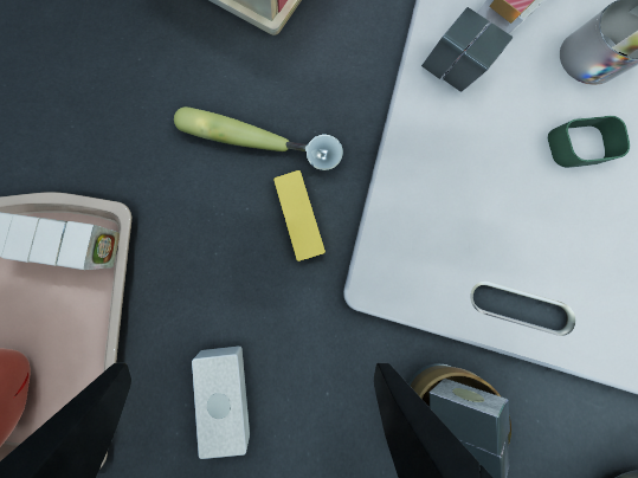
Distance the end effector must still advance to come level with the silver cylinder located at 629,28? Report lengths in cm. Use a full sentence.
Looking down the gripper's axis, the fingertips are behind the silver cylinder located at 629,28 by 21.7 centimeters.
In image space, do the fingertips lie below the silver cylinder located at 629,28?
Yes.
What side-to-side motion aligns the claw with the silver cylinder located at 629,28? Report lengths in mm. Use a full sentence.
Laterally, the silver cylinder located at 629,28 lies away from the gripper tips by 310 millimeters right.
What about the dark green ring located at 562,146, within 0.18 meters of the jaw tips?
no
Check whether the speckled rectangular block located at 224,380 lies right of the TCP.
no
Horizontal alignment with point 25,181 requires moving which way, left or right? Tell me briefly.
Point 25,181 lies to the gripper's left.
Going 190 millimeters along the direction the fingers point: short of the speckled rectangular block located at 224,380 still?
no
